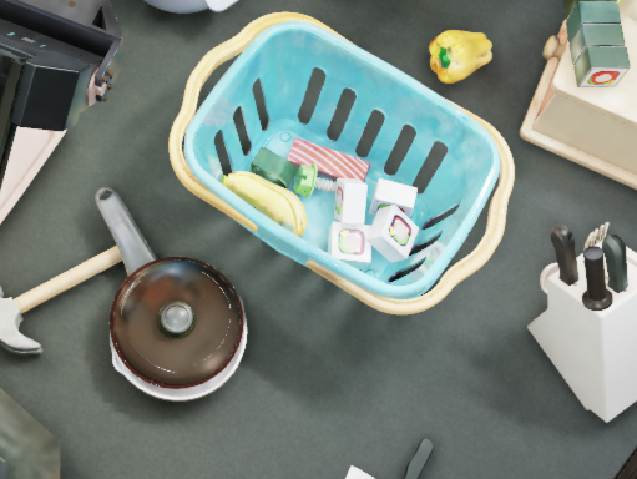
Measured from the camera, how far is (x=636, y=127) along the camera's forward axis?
3.096 ft

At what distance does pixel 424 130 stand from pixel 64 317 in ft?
1.175

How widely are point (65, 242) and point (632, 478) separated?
542 mm

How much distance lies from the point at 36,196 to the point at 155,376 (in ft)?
0.695

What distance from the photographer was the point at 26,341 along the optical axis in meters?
0.899

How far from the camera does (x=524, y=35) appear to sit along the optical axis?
108.2 cm

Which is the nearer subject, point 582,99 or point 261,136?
point 582,99

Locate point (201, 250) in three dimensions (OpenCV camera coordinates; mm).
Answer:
(-107, 10, 970)

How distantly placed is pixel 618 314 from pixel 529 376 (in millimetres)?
135

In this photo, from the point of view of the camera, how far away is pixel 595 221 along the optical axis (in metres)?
1.022

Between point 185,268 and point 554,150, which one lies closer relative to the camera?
point 185,268

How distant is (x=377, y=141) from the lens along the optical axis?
982 mm

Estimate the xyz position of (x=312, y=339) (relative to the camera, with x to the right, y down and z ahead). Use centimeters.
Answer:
(-0.6, 9.0, 95.4)

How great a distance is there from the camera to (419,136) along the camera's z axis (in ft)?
3.101

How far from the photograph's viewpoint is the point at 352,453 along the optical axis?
924 millimetres

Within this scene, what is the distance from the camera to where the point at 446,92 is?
41.37 inches
